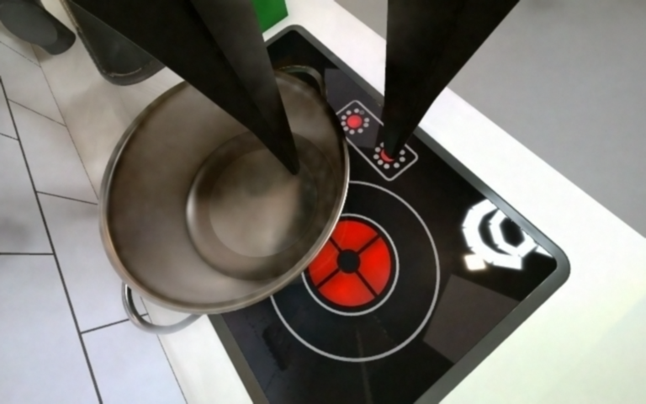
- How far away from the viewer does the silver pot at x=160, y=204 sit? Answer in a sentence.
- The distance from the camera to the silver pot at x=160, y=204 comes out to 12.5cm.
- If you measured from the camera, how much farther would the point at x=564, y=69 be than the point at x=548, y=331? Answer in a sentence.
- Relative to the point at x=548, y=331, the point at x=564, y=69 is further back by 16.5cm.
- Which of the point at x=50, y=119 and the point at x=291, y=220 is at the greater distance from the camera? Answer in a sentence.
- Between the point at x=50, y=119 and the point at x=291, y=220, the more distant from the lens is the point at x=50, y=119.
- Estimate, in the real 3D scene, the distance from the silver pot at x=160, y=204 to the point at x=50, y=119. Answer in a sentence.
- As the crow flies, the silver pot at x=160, y=204 to the point at x=50, y=119 is 16.7cm.
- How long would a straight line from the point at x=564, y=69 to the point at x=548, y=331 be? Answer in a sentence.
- Going straight from the point at x=564, y=69 to the point at x=548, y=331 covers 36.3cm.
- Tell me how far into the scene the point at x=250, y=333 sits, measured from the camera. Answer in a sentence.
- The estimated depth of the point at x=250, y=333 from the camera is 12.3cm.
